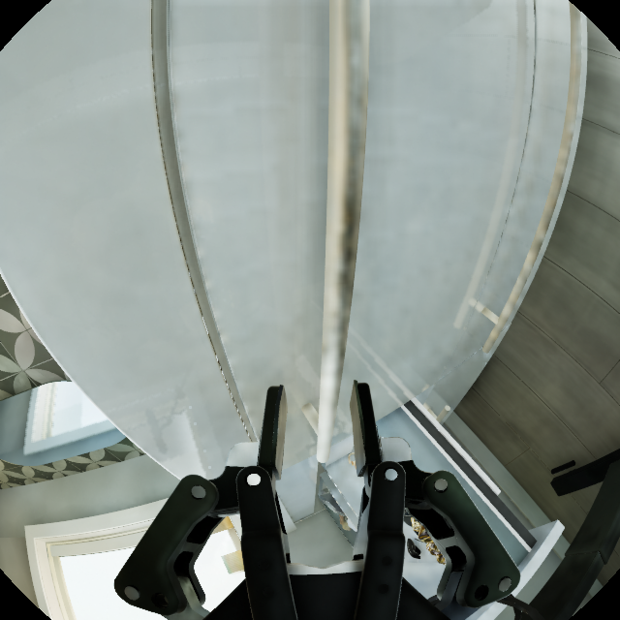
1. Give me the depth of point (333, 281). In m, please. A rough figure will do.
0.09
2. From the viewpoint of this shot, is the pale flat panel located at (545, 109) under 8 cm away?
No
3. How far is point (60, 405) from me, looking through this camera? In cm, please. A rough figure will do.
56
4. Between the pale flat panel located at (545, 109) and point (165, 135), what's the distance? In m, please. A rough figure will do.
0.29
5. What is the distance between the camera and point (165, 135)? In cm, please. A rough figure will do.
8
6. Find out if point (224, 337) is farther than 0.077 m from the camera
Yes
